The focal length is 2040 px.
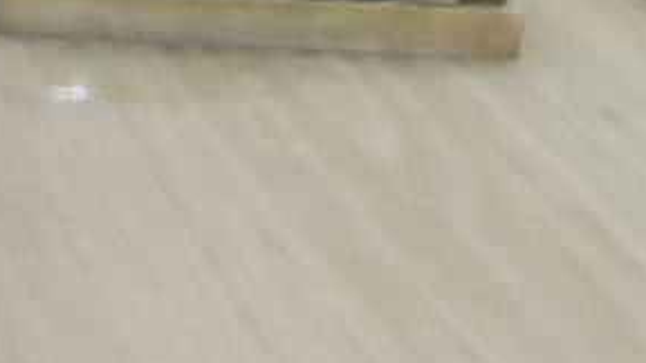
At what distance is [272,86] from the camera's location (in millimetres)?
572

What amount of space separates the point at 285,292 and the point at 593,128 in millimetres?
148

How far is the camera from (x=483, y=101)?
580 millimetres

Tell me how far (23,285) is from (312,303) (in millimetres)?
63

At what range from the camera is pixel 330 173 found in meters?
0.52

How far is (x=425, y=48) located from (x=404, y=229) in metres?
0.13

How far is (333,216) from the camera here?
1.624 feet

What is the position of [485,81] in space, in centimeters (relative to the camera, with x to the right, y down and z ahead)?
(4.8, -2.9, 59.5)

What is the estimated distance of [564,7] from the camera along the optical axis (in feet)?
2.20

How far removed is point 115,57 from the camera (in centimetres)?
58.0

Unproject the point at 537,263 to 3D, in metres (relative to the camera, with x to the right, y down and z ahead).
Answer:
(0.051, 0.019, 0.483)

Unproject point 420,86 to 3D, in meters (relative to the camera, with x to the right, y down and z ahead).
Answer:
(0.028, -0.027, 0.586)

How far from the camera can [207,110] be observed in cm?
55.0

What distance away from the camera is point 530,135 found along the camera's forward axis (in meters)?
0.56

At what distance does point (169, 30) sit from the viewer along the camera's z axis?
592mm
